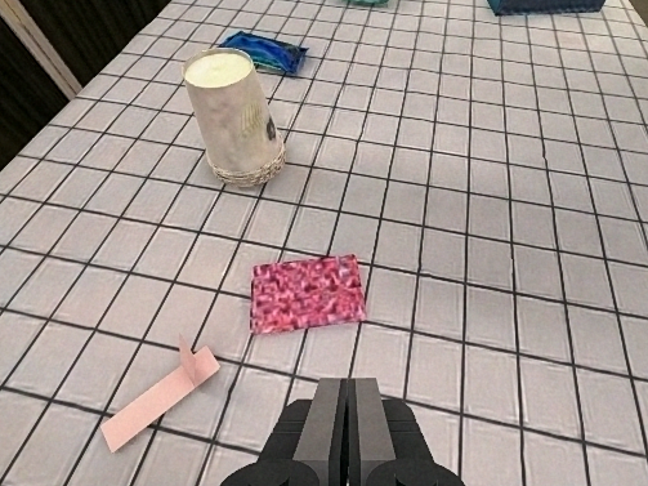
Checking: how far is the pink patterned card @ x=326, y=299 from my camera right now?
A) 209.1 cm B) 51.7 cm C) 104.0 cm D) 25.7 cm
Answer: D
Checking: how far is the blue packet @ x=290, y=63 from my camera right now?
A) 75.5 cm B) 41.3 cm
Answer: B
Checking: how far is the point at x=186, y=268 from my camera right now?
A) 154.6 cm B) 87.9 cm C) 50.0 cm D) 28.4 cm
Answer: D
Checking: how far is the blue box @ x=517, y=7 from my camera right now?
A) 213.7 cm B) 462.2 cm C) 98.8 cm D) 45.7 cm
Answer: D
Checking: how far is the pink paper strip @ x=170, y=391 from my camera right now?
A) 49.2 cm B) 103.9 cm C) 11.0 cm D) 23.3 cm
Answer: D
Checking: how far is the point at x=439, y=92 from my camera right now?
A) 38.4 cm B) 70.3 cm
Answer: A
